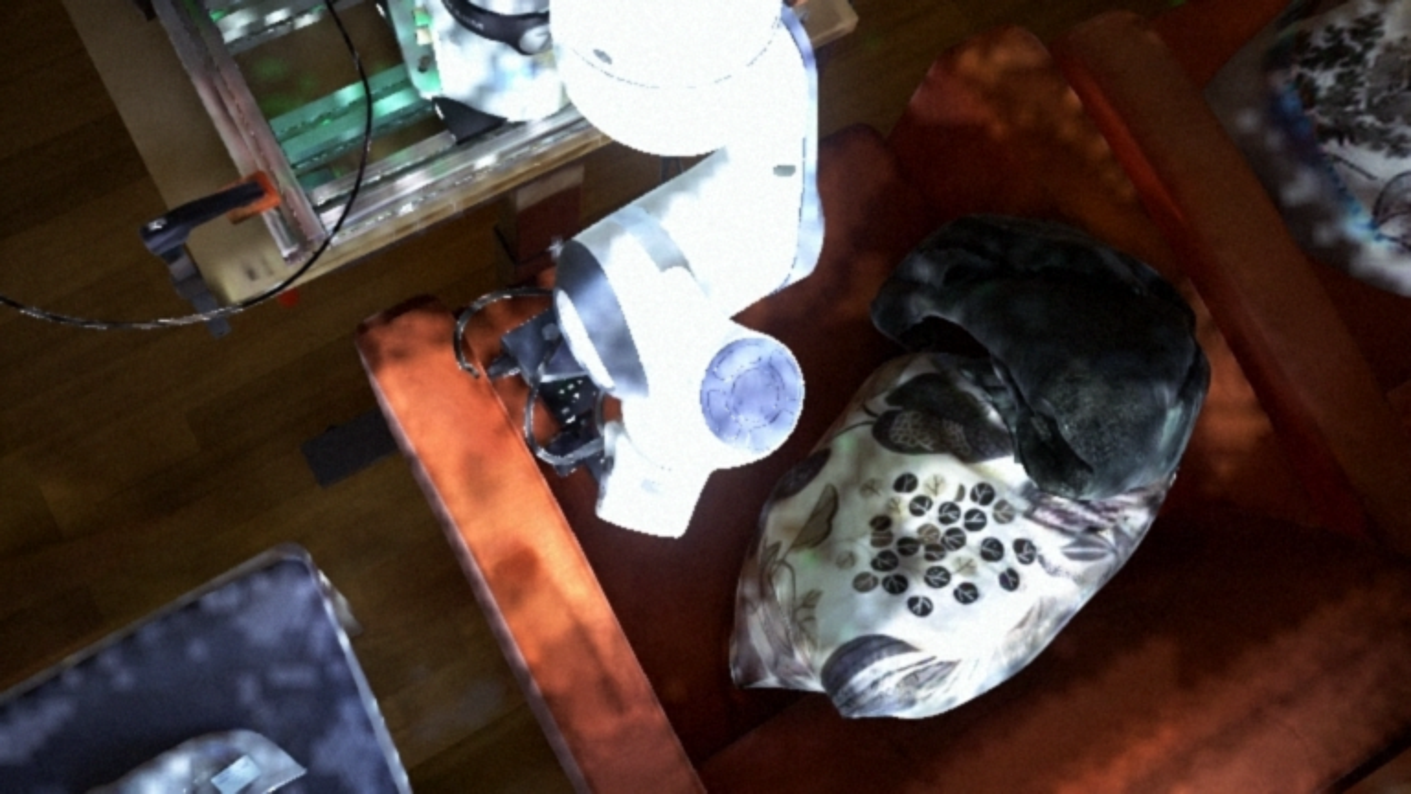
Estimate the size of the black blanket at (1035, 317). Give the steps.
Physical size ~ 29.1 cm
Edges: (943, 226), (1179, 459)
Apparent size = sqrt((1179 - 943)**2 + (459 - 226)**2) = 332 px
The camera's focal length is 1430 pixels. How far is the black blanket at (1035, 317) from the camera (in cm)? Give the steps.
Distance = focal length * physical size / apparent size = 1430 * 29.1 / 332 = 125.3 cm
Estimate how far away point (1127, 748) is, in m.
1.067
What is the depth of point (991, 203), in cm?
149.7
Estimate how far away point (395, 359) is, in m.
1.257
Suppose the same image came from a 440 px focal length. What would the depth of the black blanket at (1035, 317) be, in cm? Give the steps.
Distance = focal length * physical size / apparent size = 440 * 29.1 / 332 = 38.6 cm
